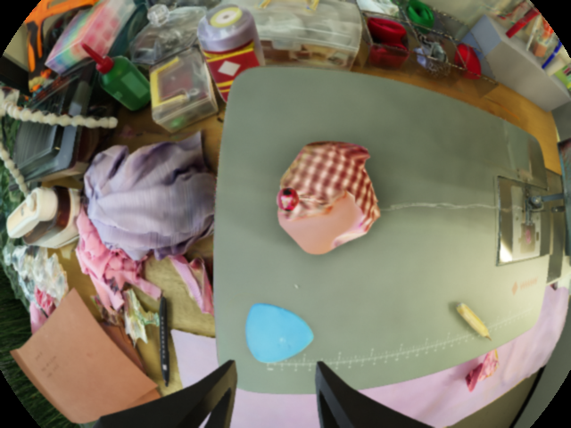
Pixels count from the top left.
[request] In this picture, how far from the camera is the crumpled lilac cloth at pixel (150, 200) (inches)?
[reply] 7.2in
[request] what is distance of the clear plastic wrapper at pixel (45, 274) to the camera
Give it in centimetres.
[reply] 18.7cm
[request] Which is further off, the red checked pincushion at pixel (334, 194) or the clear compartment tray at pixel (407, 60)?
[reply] The clear compartment tray
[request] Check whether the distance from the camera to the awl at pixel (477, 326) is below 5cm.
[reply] No
